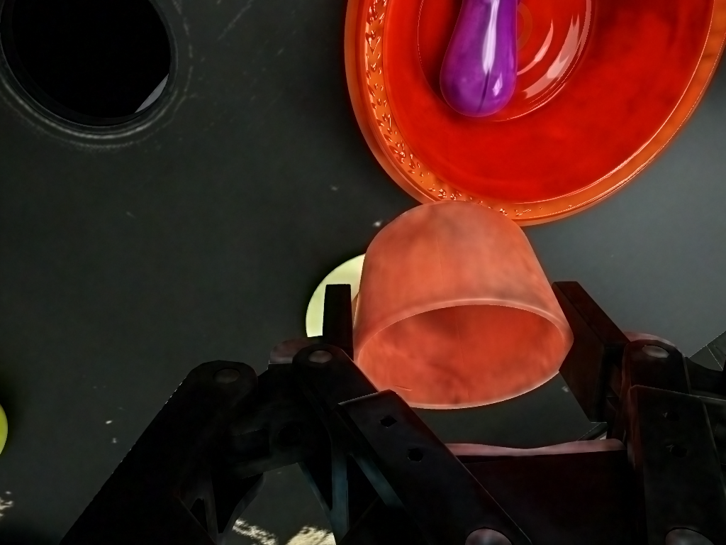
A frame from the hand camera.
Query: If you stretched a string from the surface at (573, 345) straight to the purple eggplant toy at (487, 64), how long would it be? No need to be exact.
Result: Taking depth into account, the surface at (573, 345) and the purple eggplant toy at (487, 64) are 0.17 m apart.
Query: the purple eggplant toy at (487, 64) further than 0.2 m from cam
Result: Yep
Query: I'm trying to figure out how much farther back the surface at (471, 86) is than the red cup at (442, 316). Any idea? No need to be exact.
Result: From the viewpoint, the surface at (471, 86) is farther than the red cup at (442, 316) by approximately 0.08 m.
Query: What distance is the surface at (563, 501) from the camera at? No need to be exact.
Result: The camera is separated from the surface at (563, 501) by 0.09 m.
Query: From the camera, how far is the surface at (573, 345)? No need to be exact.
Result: The depth of the surface at (573, 345) is 0.15 m.
